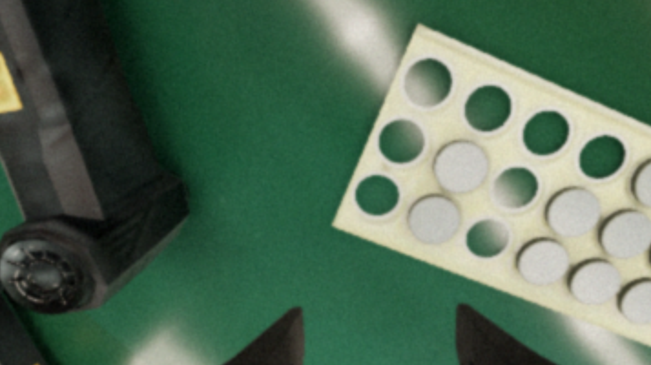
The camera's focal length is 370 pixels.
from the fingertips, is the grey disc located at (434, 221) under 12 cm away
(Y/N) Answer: Y.
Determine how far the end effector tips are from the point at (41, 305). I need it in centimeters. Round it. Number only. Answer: 11
